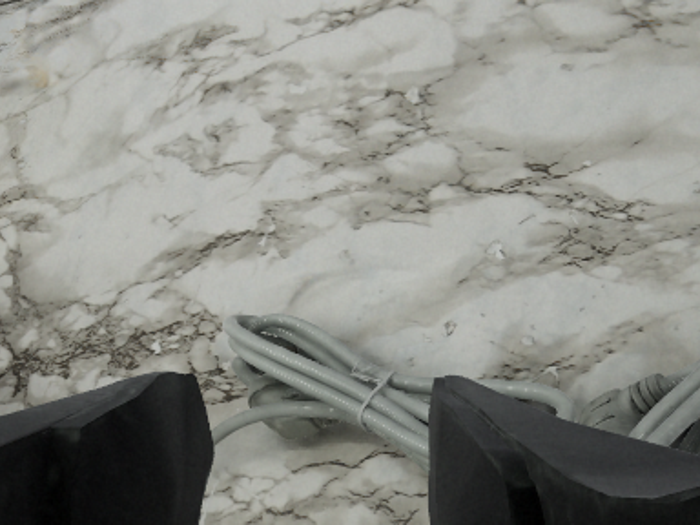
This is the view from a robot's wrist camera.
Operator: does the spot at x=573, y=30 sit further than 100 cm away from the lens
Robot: nope
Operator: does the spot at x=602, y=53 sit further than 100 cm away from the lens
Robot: nope
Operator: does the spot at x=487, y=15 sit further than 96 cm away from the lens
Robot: nope
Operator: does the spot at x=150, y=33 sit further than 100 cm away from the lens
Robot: nope
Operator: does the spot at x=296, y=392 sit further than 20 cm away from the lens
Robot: yep
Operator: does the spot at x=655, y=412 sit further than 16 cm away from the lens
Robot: yep
